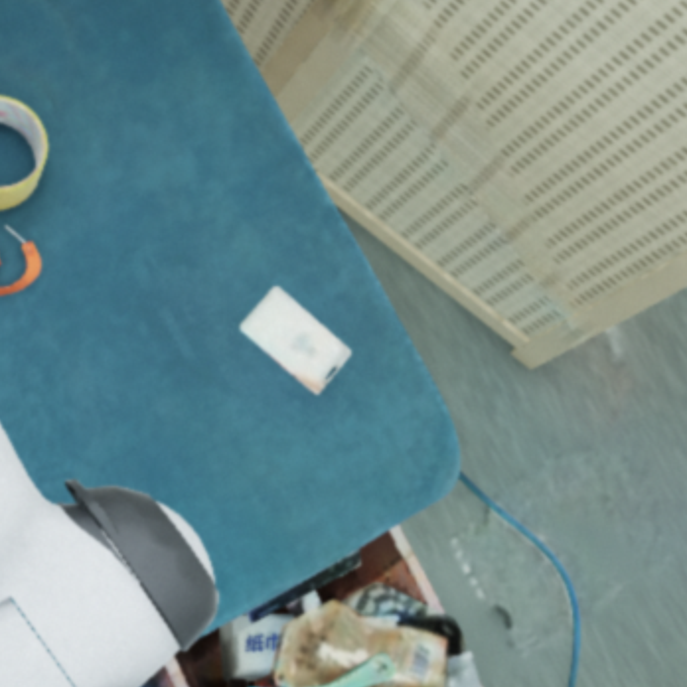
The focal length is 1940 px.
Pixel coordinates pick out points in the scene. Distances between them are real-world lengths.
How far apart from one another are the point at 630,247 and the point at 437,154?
0.264 metres

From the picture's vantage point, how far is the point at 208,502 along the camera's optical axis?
67.64 inches

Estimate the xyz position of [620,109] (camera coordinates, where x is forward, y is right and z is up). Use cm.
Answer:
(204.3, 28.8, 24.3)

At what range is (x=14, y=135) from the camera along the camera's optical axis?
175.8 cm

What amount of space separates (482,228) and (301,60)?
308 millimetres

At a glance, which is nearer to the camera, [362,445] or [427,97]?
[362,445]

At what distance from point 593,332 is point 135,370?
2.866ft

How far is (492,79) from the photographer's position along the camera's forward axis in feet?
7.030

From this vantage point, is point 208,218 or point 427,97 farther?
point 427,97

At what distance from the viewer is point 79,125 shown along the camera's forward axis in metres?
1.778

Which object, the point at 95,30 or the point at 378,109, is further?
the point at 378,109

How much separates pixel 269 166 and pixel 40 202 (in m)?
0.219

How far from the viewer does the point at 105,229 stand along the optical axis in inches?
69.22

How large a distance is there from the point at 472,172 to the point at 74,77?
0.673m

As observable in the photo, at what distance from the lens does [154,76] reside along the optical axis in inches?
71.27

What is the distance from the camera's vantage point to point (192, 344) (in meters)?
1.752

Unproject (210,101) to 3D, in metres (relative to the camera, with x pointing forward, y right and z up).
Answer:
(1.819, -0.125, 0.226)

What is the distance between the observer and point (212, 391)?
68.73 inches

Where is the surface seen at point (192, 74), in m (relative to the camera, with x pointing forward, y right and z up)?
(1.821, -0.142, 0.252)

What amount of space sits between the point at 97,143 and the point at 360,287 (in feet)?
0.908

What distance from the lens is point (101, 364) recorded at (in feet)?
5.657
